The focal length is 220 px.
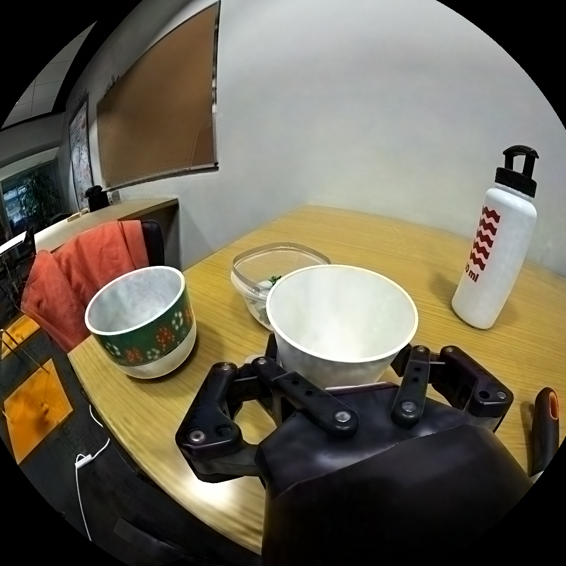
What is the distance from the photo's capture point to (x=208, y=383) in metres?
0.091

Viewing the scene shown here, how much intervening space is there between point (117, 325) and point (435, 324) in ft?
1.430

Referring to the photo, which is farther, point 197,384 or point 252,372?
point 197,384

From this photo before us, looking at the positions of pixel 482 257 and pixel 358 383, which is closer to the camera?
pixel 358 383

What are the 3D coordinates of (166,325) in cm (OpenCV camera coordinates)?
(-10.2, 3.7, 17.2)

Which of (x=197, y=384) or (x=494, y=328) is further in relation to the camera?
(x=494, y=328)

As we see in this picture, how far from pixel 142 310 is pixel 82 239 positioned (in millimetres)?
416

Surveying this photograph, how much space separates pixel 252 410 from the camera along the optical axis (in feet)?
0.602

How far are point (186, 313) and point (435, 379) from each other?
0.212 metres

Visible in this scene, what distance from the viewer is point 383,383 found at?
0.088 metres

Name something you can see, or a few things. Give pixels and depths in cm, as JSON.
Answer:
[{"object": "mug", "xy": [139, 334], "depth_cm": 15.3}, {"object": "white water bottle", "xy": [497, 255], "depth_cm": 19.6}]

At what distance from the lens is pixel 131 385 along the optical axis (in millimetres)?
192

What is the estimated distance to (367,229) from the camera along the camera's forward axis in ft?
2.023

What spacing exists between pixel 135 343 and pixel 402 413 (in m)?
0.191

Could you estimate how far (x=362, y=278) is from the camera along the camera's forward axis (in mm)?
155

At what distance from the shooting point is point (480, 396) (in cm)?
6.1

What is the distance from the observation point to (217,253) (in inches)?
18.65

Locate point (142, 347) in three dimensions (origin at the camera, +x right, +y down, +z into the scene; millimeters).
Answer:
(-122, 56, 160)
